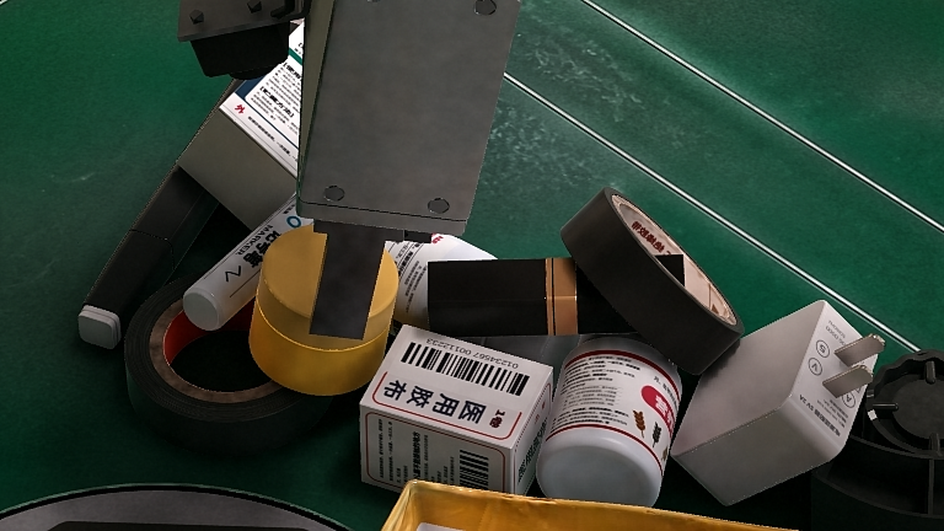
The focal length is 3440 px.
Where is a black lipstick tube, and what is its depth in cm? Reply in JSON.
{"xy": [473, 288], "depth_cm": 99.6}
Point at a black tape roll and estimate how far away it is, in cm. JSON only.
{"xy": [660, 317], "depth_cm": 98.4}
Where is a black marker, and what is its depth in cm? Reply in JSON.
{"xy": [186, 210], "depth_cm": 106.4}
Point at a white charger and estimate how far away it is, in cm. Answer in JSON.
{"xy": [802, 401], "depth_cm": 96.2}
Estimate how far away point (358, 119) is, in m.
0.85
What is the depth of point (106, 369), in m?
1.04
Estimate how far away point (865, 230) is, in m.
1.08
